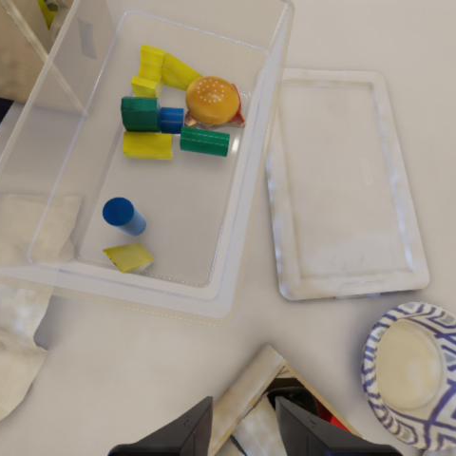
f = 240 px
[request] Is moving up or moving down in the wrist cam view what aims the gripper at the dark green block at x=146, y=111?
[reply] up
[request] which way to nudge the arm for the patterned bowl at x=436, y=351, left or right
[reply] right
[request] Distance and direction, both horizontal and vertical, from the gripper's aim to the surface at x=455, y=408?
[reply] 9.8 inches right / 3.5 inches down
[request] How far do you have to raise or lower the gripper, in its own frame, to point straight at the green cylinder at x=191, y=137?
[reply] 9.0 inches up
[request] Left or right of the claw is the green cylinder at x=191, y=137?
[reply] left
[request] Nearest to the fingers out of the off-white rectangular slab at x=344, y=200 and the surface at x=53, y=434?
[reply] the surface at x=53, y=434
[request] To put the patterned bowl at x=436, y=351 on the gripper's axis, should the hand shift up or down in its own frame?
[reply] down
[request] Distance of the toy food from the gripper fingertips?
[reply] 12.4 inches
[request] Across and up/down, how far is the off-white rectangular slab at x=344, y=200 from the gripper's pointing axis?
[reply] 5.8 inches right / 6.1 inches up
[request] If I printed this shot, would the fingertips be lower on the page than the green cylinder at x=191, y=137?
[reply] yes
